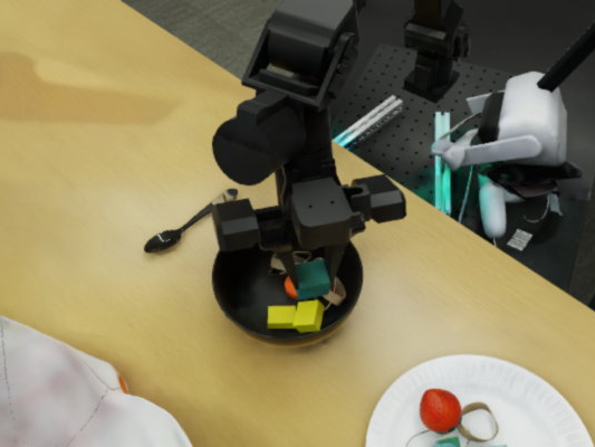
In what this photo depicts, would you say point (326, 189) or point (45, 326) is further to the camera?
point (45, 326)

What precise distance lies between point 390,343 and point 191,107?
0.498 metres

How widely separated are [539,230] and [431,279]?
328 millimetres

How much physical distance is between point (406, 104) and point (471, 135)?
243 millimetres

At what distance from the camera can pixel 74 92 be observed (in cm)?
107.8

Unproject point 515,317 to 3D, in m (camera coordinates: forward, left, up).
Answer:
(0.793, -0.255, -0.111)

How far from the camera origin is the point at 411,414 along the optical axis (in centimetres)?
71.9

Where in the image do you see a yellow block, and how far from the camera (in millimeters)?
[313,320], 763 millimeters

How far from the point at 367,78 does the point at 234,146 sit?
31.67 inches

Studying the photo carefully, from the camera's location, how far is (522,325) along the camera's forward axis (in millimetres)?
786

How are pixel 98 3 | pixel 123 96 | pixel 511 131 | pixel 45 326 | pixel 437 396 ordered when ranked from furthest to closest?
pixel 98 3 > pixel 123 96 > pixel 511 131 > pixel 45 326 > pixel 437 396

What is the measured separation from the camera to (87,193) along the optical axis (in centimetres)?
93.8

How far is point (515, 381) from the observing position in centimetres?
72.3

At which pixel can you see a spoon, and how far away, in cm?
(170, 237), 88.2 cm

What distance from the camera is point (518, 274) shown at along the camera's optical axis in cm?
83.1

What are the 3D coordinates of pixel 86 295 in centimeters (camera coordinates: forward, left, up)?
(83.1, 26.3, -9.0)

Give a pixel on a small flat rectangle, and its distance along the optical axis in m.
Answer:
(521,241), 1.050 m

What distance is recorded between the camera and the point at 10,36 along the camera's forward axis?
1180 mm

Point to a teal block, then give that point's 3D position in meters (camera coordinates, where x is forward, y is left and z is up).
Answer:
(310, 285), at (0.695, -0.014, -0.064)

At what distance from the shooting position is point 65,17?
1.211 m

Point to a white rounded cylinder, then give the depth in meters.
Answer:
(492, 191), 1.004 meters

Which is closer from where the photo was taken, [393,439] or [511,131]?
[393,439]
